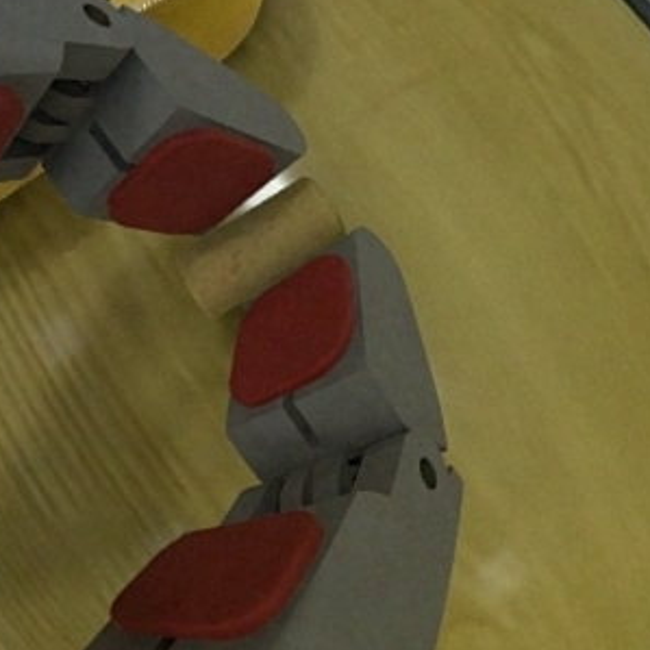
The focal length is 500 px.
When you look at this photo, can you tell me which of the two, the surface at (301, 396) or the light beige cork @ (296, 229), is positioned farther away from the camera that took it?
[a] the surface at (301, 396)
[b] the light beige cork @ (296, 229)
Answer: [b] the light beige cork @ (296, 229)
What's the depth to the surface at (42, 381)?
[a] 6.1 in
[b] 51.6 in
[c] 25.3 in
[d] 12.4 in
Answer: [a] 6.1 in
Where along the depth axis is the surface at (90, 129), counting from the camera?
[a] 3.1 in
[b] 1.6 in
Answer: [a] 3.1 in
